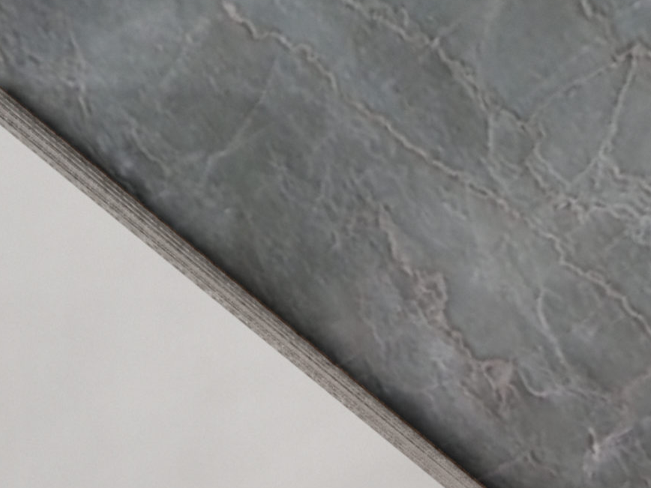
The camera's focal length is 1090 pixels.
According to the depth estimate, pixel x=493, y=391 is 22.5 centimeters from the camera.
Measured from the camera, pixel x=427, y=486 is 21.5 centimeters away.
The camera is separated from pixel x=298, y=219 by 21.2 centimeters.
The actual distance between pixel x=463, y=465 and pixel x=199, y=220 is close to 7.6 centimeters.
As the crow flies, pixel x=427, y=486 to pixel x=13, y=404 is 8.1 centimeters.
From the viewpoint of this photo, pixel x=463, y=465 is 23.1 centimeters away.
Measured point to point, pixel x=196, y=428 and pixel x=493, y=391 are 6.1 centimeters apart.
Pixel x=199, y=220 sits 21.2 centimeters from the camera.
